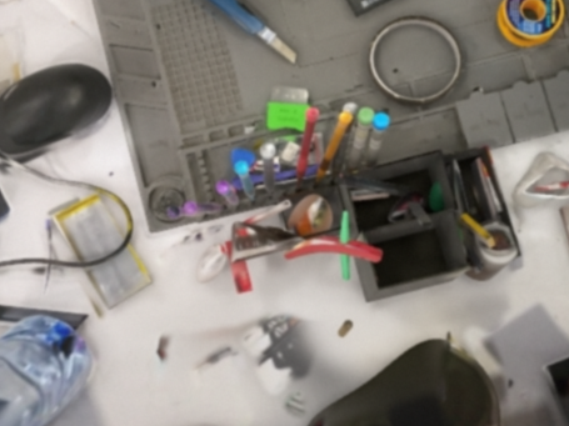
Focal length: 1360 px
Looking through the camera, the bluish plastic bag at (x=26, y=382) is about 1.21 metres away.
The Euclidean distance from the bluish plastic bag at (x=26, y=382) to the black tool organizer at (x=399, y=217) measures 0.36 metres.
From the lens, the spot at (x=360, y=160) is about 1.21 metres away.
